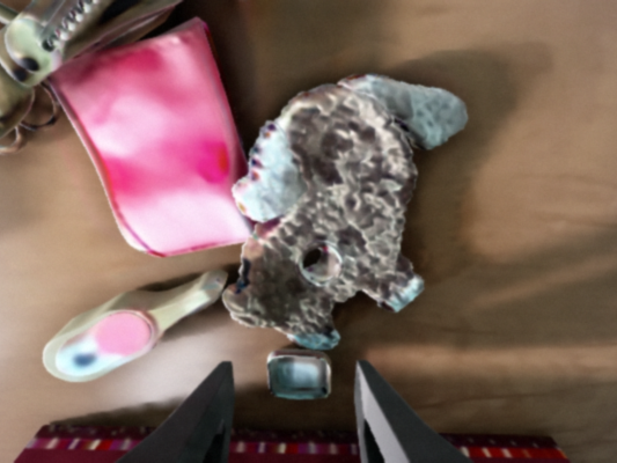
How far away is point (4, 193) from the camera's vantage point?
98 mm

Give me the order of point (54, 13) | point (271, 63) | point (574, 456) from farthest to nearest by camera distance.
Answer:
1. point (574, 456)
2. point (271, 63)
3. point (54, 13)

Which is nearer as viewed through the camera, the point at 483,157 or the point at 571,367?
the point at 483,157

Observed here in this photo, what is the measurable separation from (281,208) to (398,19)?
52mm

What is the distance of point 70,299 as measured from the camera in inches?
4.27

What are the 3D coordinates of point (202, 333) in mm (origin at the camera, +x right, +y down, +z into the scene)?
(-33, 32, 113)

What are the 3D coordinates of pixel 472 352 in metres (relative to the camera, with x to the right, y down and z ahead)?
(0.053, 0.039, 0.118)

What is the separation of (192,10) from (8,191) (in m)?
0.068

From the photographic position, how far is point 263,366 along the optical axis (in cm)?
11.8

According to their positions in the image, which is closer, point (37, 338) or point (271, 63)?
point (271, 63)

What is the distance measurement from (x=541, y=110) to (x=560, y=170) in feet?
0.058

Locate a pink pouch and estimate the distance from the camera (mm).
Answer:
(173, 118), 81 mm

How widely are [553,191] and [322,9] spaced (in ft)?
0.254

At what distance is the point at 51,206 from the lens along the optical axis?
99mm

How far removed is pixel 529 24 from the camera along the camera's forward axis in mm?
87

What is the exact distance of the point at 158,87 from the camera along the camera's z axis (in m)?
0.077

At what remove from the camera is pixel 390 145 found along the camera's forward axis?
3.36 inches

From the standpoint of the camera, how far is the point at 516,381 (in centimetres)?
12.2
